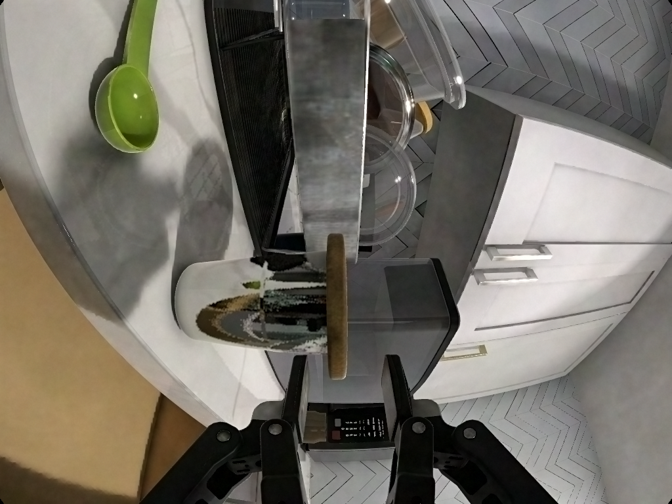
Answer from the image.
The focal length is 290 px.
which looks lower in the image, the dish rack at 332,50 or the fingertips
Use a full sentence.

In the image, the fingertips appear lower than the dish rack at 332,50.

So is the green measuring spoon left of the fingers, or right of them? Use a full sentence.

Compared with the jaws, the green measuring spoon is off to the left.

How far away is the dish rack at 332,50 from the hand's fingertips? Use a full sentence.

The distance from the fingertips to the dish rack at 332,50 is 209 millimetres.

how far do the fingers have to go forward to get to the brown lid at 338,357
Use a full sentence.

The along-axis distance from the fingertips to the brown lid at 338,357 works out to 12 millimetres.

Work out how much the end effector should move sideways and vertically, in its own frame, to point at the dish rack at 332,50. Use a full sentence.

To center the dish rack at 332,50 on the tool axis, the gripper moves 6 millimetres left and 171 millimetres up.

